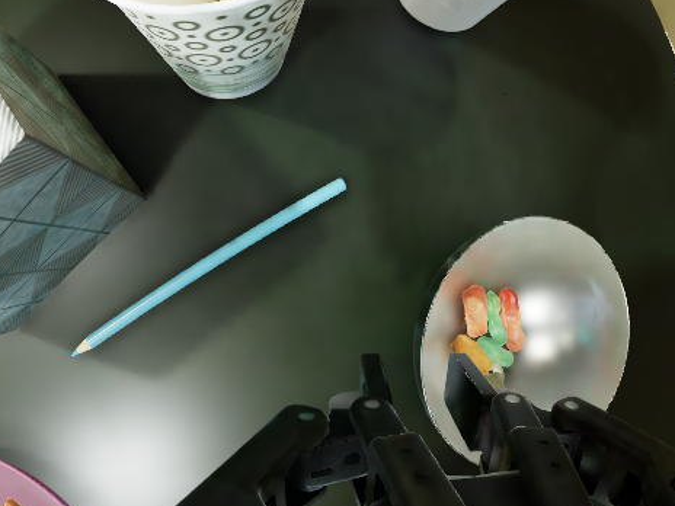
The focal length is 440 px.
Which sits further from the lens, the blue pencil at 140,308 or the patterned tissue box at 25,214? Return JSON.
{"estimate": "blue pencil"}

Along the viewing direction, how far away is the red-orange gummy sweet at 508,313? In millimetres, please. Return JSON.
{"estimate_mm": 236}

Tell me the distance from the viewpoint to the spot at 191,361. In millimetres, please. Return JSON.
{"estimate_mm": 218}

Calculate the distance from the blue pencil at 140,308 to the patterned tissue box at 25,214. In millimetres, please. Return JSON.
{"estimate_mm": 100}

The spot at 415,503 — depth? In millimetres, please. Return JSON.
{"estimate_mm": 70}

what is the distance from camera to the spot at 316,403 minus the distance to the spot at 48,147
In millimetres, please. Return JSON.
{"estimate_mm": 127}

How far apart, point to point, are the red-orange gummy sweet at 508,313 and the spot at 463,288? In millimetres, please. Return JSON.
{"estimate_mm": 32}

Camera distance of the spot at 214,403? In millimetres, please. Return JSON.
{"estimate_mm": 219}

